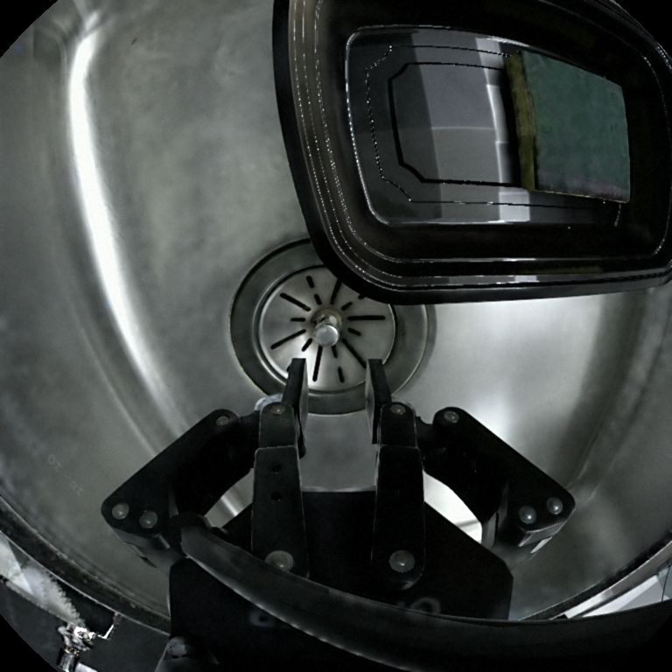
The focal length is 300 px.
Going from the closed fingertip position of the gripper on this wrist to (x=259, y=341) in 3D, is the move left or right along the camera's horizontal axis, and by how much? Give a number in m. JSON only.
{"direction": "left", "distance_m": 0.047}

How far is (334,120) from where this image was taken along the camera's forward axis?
0.100 meters

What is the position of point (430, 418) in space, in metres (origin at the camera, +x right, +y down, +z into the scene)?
(0.065, 0.057, 0.196)

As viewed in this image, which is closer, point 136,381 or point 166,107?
point 166,107

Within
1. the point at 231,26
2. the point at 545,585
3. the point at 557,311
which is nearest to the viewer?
the point at 231,26

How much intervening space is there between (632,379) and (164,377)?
38.2 centimetres

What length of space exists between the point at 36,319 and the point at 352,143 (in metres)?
0.173

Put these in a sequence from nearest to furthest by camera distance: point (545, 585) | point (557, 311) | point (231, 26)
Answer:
point (231, 26) → point (557, 311) → point (545, 585)

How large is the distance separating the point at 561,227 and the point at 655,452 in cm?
23.7

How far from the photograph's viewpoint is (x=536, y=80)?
0.263 feet

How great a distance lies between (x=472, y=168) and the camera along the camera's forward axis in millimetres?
122

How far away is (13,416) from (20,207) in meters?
0.097

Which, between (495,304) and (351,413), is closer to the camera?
(495,304)

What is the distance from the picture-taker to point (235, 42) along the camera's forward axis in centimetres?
9.2

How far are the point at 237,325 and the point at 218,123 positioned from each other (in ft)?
0.370

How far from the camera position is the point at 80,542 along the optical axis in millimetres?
85

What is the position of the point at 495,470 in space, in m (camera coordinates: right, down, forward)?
(0.048, 0.040, 0.075)

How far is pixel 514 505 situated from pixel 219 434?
91 mm

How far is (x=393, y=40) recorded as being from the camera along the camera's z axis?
0.092 metres

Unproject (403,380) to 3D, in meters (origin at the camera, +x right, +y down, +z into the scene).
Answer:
(0.043, 0.028, 0.185)

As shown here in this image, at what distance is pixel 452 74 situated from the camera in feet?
0.323

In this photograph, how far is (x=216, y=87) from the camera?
0.342ft

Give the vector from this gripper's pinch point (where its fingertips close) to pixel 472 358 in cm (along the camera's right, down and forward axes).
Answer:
(8.4, -0.6, 2.6)

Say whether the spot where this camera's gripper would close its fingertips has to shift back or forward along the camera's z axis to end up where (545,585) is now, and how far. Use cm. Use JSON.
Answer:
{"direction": "forward", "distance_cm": 3.2}

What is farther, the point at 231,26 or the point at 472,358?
the point at 472,358

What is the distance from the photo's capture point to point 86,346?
0.408 ft

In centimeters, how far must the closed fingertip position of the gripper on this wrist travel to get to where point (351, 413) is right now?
6.0
